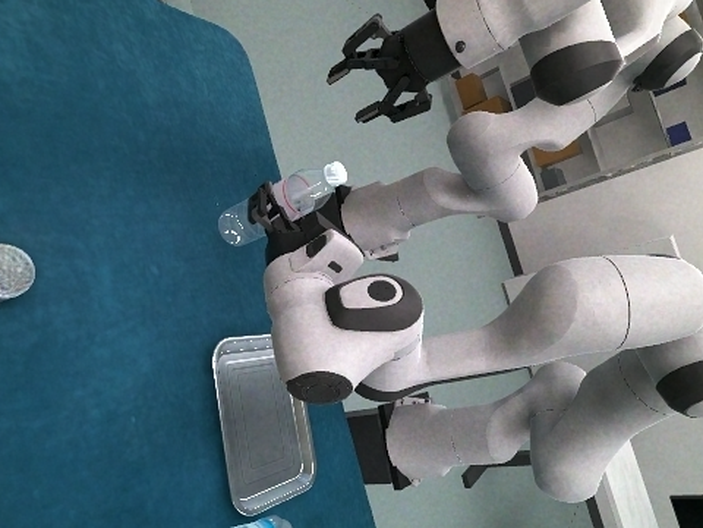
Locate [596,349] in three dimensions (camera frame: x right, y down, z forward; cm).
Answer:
(27.6, 9.7, 59.0)

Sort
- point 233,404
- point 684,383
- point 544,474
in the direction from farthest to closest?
point 544,474 > point 233,404 > point 684,383

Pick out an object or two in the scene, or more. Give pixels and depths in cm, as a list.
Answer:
- clear water bottle [312,184]: 71.0 cm
- metal tray [258,411]: 81.5 cm

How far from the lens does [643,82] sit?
35.81 inches

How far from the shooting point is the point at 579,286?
569mm

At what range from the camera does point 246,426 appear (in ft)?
2.58

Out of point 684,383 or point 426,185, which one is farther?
point 426,185

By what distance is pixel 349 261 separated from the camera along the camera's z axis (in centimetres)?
63.2

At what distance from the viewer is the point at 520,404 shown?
95.8 centimetres

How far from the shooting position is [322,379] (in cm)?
52.7

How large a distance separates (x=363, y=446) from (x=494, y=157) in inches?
25.33

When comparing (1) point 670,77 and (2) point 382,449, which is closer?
(1) point 670,77

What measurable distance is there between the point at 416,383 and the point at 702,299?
12.86 inches

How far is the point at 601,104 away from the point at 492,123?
209mm

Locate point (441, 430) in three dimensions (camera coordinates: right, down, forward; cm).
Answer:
(17.6, 32.6, 101.1)

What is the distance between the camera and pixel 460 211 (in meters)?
1.06

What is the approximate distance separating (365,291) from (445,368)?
16.5 cm

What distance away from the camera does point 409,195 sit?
3.538ft
